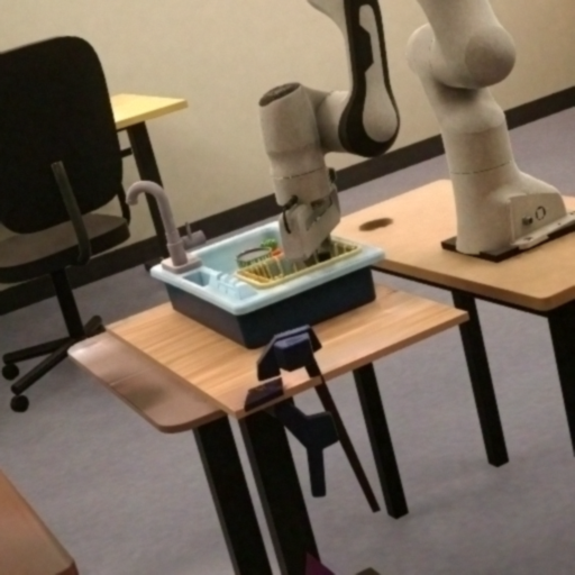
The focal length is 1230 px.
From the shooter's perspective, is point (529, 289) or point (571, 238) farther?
point (571, 238)

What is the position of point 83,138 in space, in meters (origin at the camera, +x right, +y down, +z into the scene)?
(-0.632, -0.461, 3.799)

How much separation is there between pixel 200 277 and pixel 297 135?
33.6cm

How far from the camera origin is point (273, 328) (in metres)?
1.880

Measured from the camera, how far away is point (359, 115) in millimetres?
1835

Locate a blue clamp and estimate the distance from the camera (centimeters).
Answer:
(310, 428), 172.2 centimeters

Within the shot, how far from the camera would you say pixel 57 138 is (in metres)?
3.745

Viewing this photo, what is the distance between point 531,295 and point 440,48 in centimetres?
43.1

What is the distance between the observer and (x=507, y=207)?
80.92 inches

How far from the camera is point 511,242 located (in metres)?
2.068

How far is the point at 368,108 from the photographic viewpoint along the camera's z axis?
1.837 meters

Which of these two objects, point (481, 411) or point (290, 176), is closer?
point (290, 176)

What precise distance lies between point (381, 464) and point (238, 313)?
3.116ft

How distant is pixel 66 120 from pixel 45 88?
0.124 metres

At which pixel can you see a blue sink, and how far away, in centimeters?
(219, 306), 189.1 centimeters

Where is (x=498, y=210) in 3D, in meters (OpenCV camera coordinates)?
(0.354, -0.129, 2.062)

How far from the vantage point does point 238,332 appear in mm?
1887

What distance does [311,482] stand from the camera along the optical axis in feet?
5.730

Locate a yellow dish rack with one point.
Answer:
(262, 284)

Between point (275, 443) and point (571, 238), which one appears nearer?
point (275, 443)
